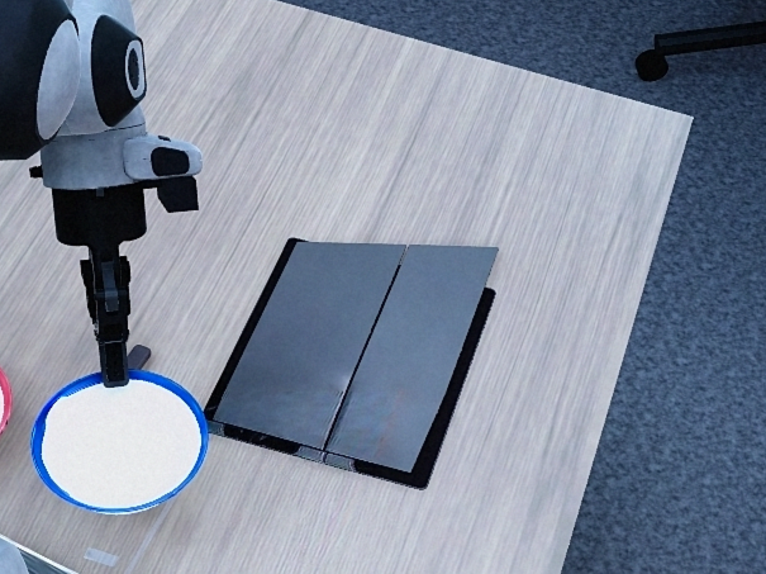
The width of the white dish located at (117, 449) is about 14 cm.
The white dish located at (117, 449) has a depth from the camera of 145 cm.
